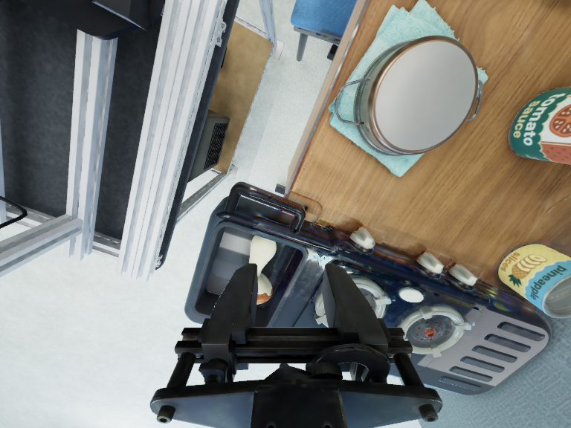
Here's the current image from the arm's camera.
Question: Please estimate the fingertips' distance from the light aqua cloth located at (418, 21). (in centimetres)
Answer: 23.4 centimeters

Question: For the gripper to line up with the silver metal pot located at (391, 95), what vertical move in the gripper frame is needed, in centimetres?
Answer: 10.8 centimeters up

Question: Compute the left/right, up/down and forward/back components of the move to pixel (566, 111), in the hand frame. (in centimetres)
Answer: 22.8 centimeters to the right, 9.7 centimeters up, 8.9 centimeters forward

Question: Estimate how much forward motion is left before the fingertips come level with the silver metal pot. (in centimetres)
Answer: 9.2 centimeters

Question: What about pixel (532, 369), within 70 centimeters of the jaw tips?
Answer: yes

